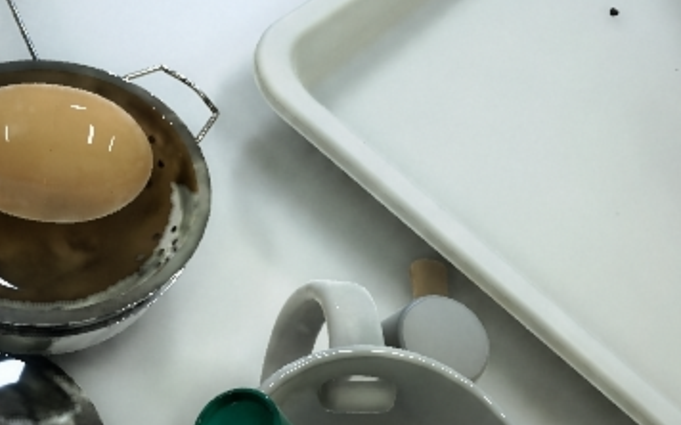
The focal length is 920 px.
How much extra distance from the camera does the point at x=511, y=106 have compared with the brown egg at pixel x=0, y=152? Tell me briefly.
Around 5.5 in, I think.
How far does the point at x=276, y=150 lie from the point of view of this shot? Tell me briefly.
14.6 in.
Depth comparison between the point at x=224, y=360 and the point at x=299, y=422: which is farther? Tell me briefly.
I'd go with the point at x=224, y=360.
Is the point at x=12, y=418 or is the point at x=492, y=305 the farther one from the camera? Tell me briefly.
The point at x=492, y=305 is deeper.
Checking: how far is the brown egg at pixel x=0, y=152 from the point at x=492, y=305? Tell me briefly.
Roughly 7.5 in.
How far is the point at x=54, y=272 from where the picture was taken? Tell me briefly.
About 12.0 in.
